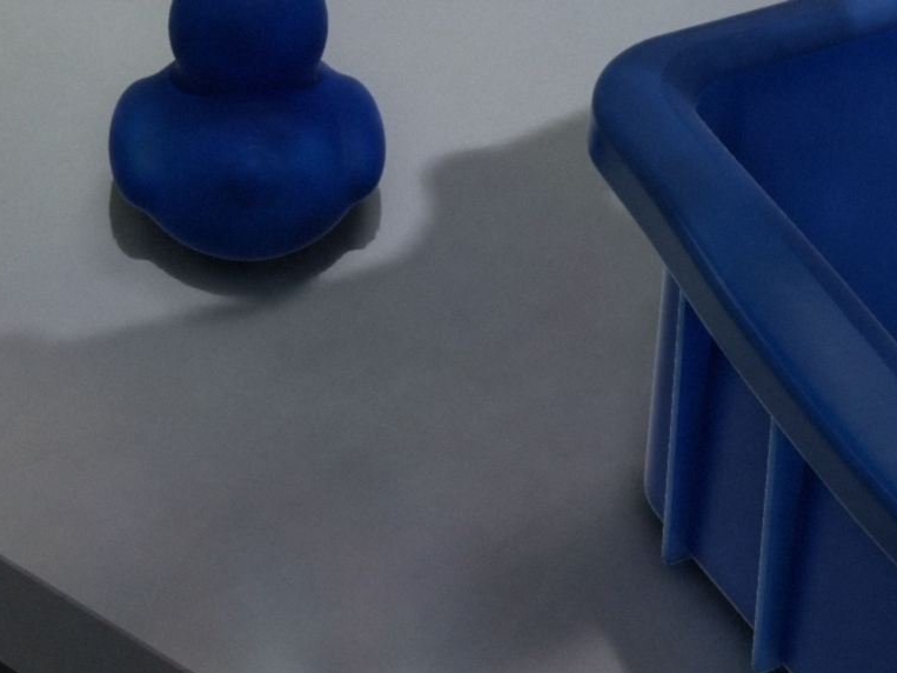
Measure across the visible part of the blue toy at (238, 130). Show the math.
Actual size ~ 4.7 cm
Edge pixels: (109, 130), (384, 130)
Apparent size = 384 - 109 = 275 px
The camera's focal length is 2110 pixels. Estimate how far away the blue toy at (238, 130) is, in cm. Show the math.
Distance = focal length * actual size / apparent size = 2110 * 4.7 / 275 = 36.1 cm
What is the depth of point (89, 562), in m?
0.306
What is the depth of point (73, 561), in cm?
30.6
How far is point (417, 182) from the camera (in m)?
0.376
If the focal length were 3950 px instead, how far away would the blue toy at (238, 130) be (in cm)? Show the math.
Distance = focal length * actual size / apparent size = 3950 * 4.7 / 275 = 67.5 cm
